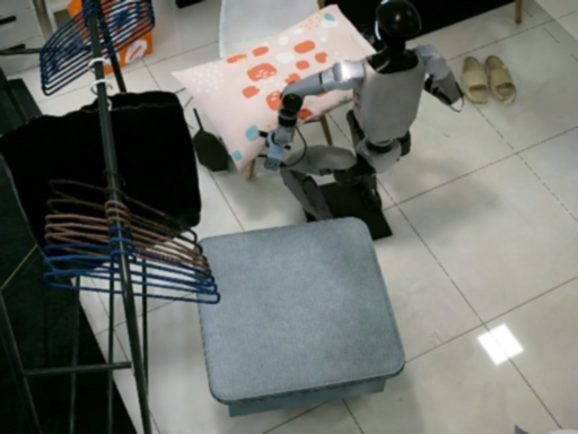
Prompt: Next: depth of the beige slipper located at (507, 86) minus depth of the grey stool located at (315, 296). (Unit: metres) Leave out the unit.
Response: 1.06

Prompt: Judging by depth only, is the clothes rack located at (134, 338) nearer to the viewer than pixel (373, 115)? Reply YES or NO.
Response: YES.

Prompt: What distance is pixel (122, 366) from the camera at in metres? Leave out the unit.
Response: 1.79

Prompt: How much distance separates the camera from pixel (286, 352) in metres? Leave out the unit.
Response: 2.39

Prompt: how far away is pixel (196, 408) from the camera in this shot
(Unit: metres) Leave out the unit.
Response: 2.68

